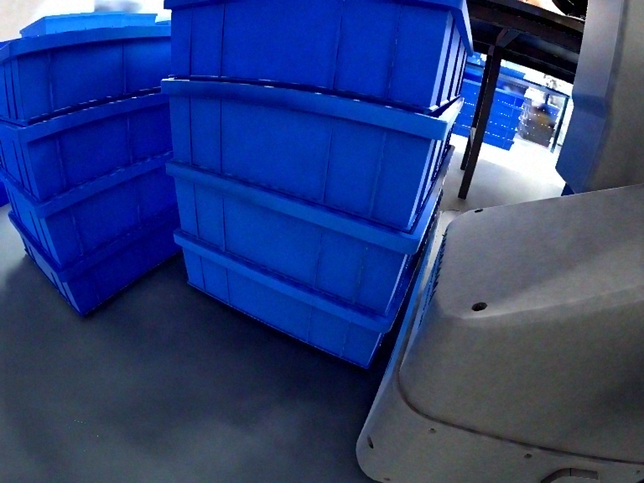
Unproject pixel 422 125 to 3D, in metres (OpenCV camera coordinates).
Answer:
(0.109, -0.127, 0.333)

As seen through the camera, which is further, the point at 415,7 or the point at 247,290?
the point at 247,290

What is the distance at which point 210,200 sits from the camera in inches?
21.63

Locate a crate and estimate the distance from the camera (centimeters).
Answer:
(350, 257), 47.4 centimeters

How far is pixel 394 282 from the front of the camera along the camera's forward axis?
45.9cm

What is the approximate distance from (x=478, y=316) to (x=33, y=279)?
3.143ft

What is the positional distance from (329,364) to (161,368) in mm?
312

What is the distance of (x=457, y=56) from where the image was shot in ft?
1.513

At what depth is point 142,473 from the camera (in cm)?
34.8

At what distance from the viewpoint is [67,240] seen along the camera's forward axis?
49.0cm

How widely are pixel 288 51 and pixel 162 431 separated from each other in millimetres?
583

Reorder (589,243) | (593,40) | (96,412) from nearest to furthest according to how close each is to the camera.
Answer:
1. (589,243)
2. (593,40)
3. (96,412)

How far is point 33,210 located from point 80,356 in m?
0.289

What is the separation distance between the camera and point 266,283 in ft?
1.828

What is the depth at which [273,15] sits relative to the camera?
0.355 m

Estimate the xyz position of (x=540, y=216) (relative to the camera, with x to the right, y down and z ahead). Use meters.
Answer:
(0.216, -0.025, 0.276)

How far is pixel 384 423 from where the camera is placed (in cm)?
30.4
